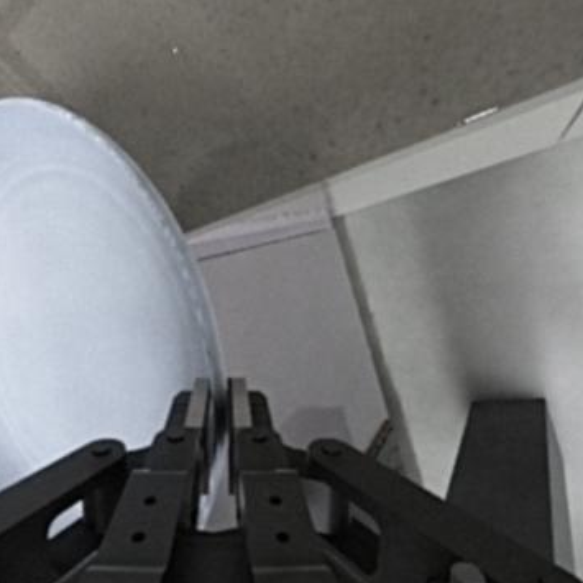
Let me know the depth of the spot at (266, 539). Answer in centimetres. about 7.4 centimetres
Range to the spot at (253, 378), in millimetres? about 619 millimetres
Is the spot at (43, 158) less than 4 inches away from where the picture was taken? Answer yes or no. no
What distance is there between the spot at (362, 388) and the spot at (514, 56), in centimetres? about 82.4 centimetres
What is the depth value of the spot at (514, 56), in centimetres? about 17.9 centimetres
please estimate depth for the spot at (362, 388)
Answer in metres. about 0.946 metres
